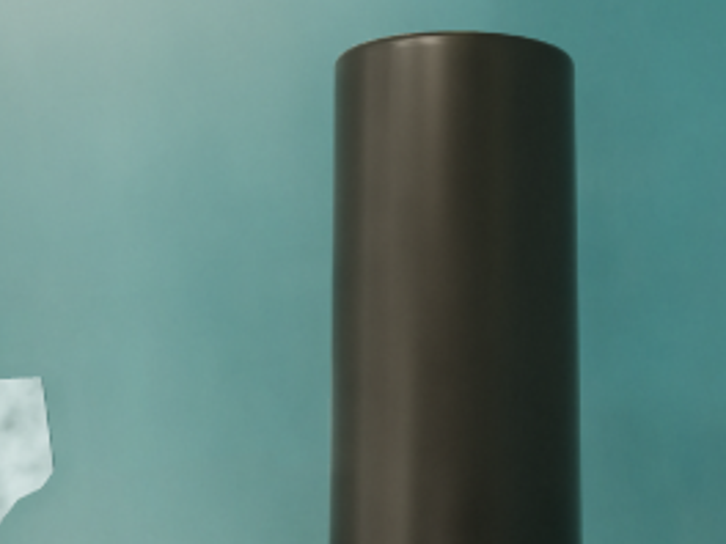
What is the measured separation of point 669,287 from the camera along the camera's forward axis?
17.5 cm

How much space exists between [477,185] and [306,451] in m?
0.09

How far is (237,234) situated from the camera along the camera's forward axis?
18.0 centimetres

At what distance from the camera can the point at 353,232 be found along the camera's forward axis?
10.1cm

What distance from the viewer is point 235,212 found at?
18.0 cm

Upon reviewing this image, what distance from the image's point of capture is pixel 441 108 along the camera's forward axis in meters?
0.10

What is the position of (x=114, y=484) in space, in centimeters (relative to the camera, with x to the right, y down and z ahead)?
(-3.6, 3.1, 17.9)

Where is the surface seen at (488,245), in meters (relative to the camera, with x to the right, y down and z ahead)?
(0.010, -0.002, 0.097)

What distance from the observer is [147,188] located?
0.18 m

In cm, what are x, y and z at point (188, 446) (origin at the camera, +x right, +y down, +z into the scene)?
(-2.5, 2.5, 17.9)

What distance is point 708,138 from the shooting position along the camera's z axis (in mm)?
176

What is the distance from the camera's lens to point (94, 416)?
0.590 ft

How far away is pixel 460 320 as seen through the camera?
0.10 meters
